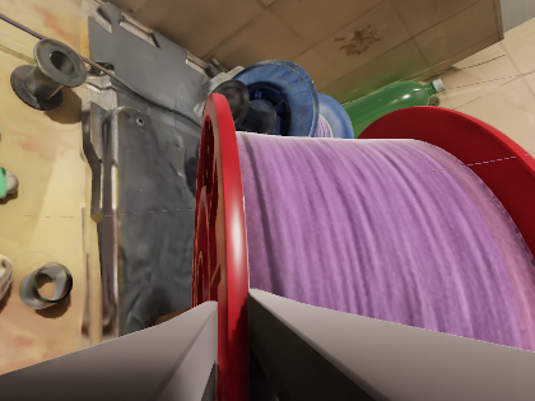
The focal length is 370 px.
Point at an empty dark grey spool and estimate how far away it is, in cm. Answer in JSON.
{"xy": [56, 57], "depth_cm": 37.4}
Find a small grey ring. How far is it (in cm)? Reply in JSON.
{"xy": [31, 301], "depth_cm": 29.2}
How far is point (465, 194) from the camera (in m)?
0.123
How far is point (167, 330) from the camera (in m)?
0.050
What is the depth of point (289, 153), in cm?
13.5
